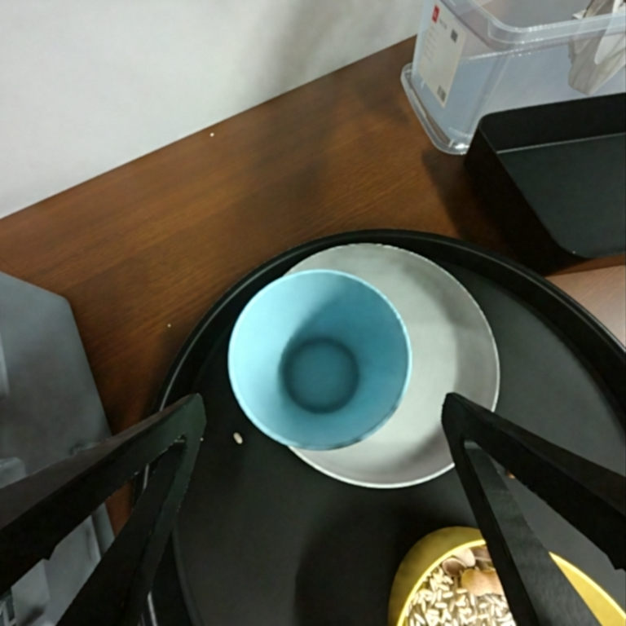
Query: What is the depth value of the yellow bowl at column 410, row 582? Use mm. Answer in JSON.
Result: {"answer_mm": 120}
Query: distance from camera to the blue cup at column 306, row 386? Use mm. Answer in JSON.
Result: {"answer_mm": 174}
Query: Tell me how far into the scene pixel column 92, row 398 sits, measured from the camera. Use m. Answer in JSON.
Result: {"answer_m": 0.198}
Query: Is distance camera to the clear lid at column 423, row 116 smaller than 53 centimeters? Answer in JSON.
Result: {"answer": true}
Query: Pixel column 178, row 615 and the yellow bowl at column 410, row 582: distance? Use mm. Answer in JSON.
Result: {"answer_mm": 139}
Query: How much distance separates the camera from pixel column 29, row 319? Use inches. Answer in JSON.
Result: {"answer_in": 7.5}
